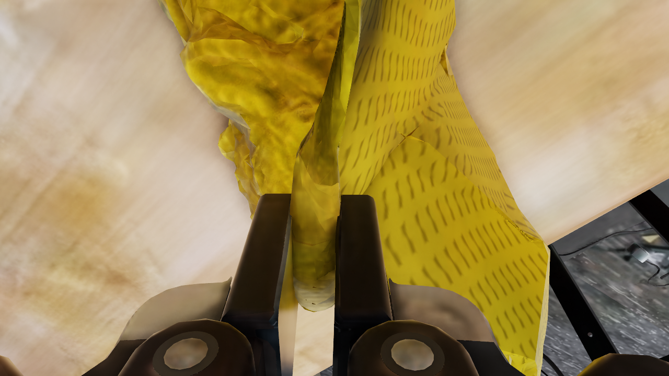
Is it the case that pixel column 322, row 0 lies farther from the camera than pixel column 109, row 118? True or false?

False.

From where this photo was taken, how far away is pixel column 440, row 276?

4.2 inches.

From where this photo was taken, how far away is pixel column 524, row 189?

7.2 inches.

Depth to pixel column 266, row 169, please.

6.5 inches.

